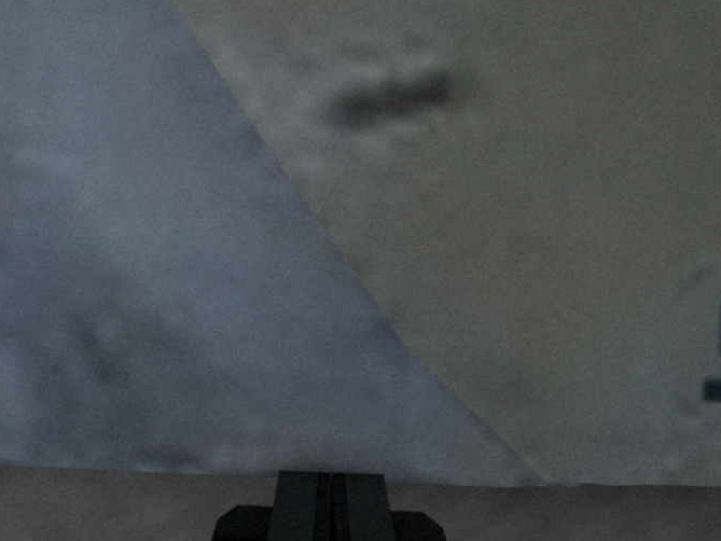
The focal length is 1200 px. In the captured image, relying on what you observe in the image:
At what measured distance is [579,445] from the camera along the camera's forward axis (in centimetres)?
15.3

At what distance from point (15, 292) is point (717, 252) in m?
0.09

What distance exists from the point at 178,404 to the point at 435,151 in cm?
4.5

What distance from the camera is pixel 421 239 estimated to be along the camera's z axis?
0.15m

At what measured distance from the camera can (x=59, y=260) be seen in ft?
0.49

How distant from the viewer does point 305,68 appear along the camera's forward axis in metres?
0.14

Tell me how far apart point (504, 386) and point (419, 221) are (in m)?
0.02

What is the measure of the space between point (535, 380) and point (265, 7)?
5.7cm

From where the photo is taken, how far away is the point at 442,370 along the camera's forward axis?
15.1 cm

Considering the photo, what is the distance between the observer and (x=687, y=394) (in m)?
0.15

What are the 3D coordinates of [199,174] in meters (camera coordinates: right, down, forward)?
(-0.020, -0.012, 0.147)

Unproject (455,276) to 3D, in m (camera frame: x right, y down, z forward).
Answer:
(0.012, 0.001, 0.149)

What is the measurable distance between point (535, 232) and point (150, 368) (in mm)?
51

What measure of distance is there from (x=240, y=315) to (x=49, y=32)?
0.135 feet

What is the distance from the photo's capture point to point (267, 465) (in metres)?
0.15

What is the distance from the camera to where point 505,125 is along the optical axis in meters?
0.15

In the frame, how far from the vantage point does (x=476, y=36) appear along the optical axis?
0.14 metres

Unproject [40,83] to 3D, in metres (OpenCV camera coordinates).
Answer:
(-0.039, -0.023, 0.145)
